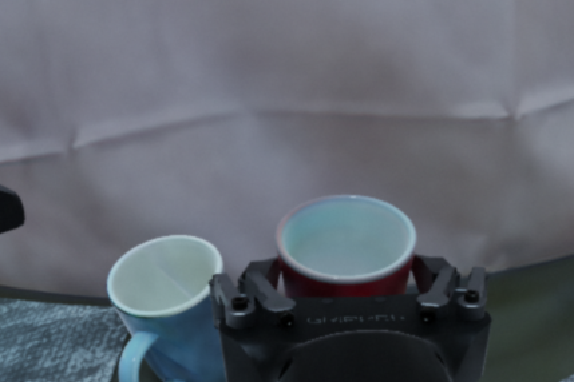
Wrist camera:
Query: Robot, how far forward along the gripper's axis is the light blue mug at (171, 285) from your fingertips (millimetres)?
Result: approx. 27 millimetres
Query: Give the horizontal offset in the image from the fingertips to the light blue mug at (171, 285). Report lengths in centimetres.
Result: 13.3 centimetres to the left
